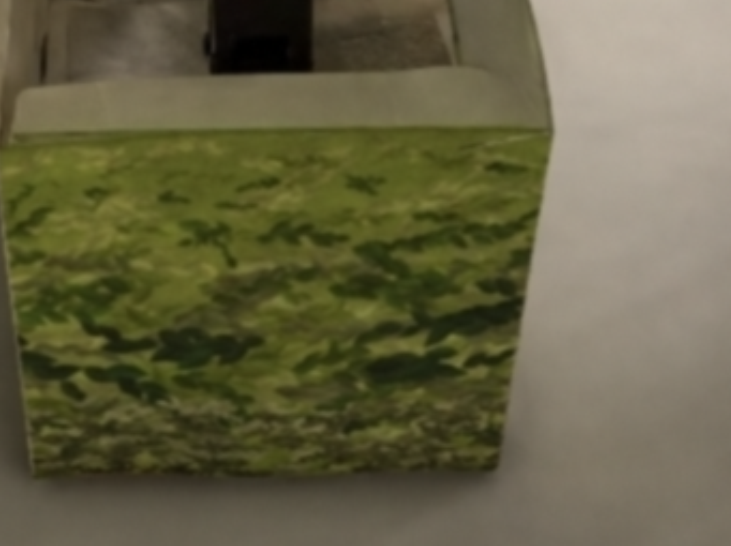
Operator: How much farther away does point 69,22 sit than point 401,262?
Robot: Depth difference is 3.7 inches.
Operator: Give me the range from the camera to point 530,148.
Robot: It's roughly 17.6 inches from the lens.
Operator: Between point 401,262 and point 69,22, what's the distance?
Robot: roughly 6.1 inches
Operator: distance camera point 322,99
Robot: Estimated at 17.6 inches.
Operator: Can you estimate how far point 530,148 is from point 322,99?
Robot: I get 2.0 inches.
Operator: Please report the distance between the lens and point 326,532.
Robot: Depth: 20.1 inches.
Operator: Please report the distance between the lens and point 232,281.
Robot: It's roughly 18.5 inches from the lens.
